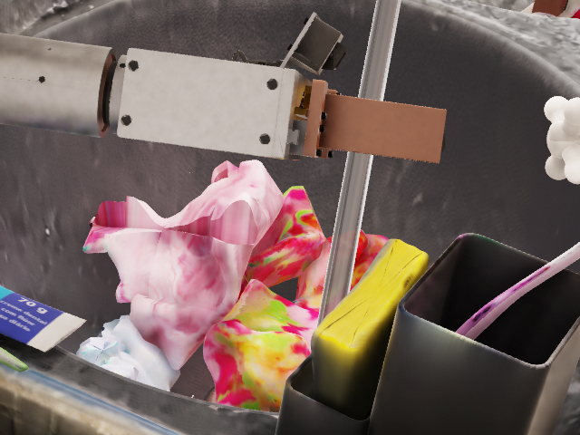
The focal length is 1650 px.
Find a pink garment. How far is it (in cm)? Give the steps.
Pixel: (179, 292)
Opposite edges: (124, 302), (262, 164)
Apparent size = √((262 − 124)² + (302 − 164)²) = 195 px
Physical size ≈ 13.5 cm
Distance from the camera = focal length × physical size ÷ apparent size = 1650 × 13.5 ÷ 195 = 114.2 cm
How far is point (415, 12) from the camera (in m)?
1.194
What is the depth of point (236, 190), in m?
1.129
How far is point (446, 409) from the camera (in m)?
0.738
